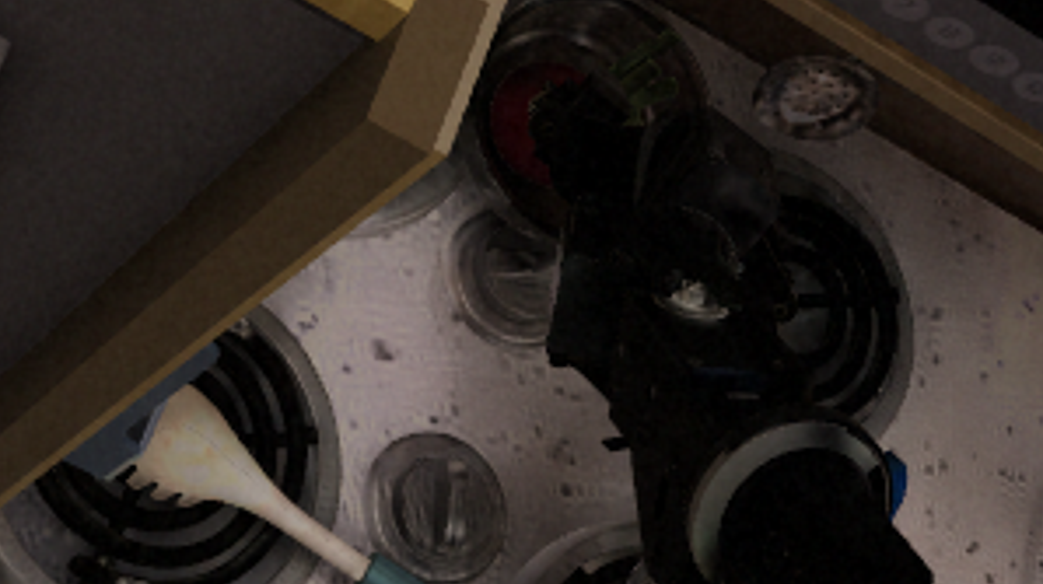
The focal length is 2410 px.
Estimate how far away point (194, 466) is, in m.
0.767
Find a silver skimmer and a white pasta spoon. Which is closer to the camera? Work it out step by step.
Silver skimmer: at (768, 92), depth ≈ 90.1 cm
White pasta spoon: at (222, 463), depth ≈ 77.3 cm
Comparison: 77.3 < 90.1
Answer: white pasta spoon
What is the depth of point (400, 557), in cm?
82.4
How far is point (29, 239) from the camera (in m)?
0.471
